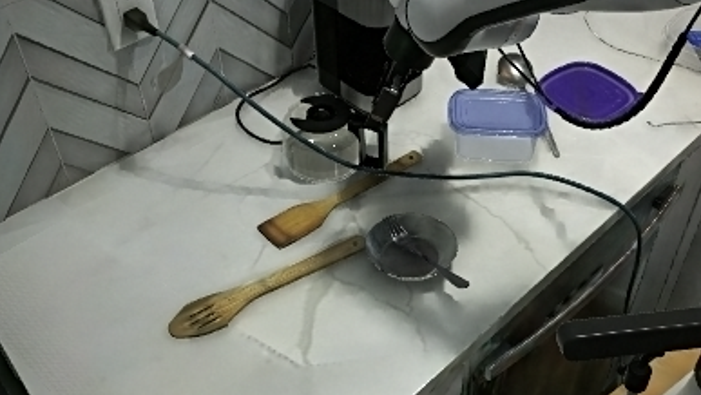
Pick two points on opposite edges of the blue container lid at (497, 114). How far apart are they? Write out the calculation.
True size ≈ 16.2 cm
Edges: (447, 114), (547, 114)
Size in pixels = 547 - 447 = 100 px
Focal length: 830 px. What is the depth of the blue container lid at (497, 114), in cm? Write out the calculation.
Distance = focal length · true size / size in pixels = 830 · 16.2 / 100 = 134.5 cm
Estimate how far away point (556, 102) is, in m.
1.484
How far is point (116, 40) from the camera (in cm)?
116.8
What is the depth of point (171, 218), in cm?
122.1
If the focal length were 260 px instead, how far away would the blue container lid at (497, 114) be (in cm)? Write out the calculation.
Distance = focal length · true size / size in pixels = 260 · 16.2 / 100 = 42.1 cm
